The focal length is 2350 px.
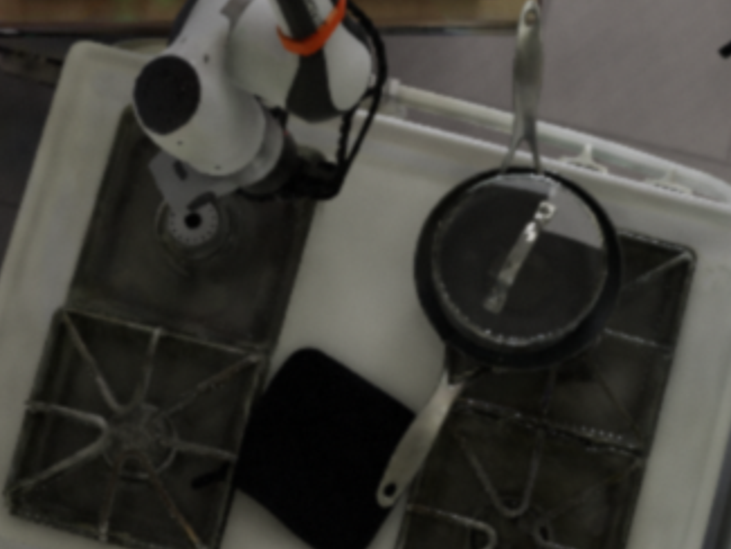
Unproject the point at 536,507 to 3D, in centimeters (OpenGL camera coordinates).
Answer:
(17.3, -23.5, -238.1)

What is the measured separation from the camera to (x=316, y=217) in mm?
2428

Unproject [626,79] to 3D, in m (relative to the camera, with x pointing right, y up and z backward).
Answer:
(0.376, 0.280, -3.378)

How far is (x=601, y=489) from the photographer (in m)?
2.330

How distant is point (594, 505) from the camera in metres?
2.383

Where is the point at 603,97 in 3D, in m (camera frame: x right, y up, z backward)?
(0.343, 0.254, -3.374)

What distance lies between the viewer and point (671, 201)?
2409 millimetres

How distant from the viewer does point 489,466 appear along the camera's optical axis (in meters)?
2.392

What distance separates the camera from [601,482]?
7.648 feet

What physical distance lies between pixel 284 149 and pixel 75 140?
286 millimetres

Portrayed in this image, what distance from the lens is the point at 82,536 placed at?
2374 millimetres

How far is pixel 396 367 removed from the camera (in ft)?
7.864

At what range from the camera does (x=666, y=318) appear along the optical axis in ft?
7.884
